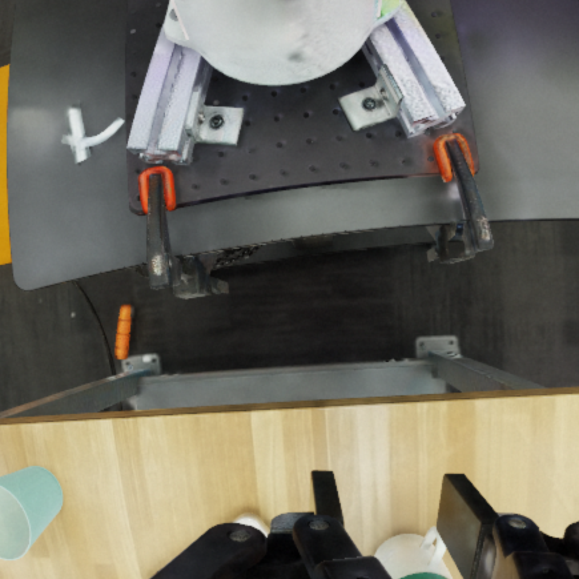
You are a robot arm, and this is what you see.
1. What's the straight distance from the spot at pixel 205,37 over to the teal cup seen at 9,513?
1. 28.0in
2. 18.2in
2
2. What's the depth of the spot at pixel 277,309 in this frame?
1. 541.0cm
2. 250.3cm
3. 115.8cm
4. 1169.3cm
3
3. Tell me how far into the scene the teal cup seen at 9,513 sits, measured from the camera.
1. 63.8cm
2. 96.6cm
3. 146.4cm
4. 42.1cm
4
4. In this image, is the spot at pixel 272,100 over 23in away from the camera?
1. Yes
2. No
2
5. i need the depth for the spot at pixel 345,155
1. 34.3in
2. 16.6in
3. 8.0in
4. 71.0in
2
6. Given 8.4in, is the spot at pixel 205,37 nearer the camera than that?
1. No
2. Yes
1
